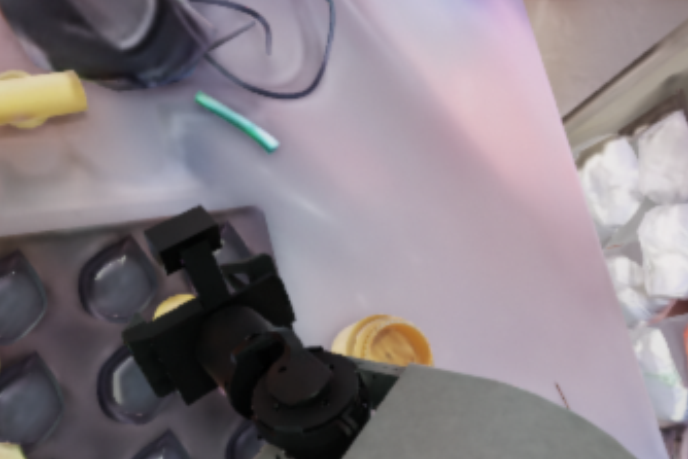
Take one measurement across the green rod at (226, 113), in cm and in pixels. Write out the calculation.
Physical size: about 10.8 cm
Endpoints: (196, 92), (275, 148)
Size in the image = sqrt((275 - 196)^2 + (148 - 92)^2) = 97 px
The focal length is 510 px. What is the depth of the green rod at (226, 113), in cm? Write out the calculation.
Distance = focal length * physical size / size in the image = 510 * 10.8 / 97 = 56.8 cm
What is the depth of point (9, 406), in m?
0.459
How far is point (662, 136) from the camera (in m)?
1.242
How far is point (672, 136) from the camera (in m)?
1.220
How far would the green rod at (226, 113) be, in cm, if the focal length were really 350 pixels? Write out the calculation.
Distance = focal length * physical size / size in the image = 350 * 10.8 / 97 = 39.0 cm
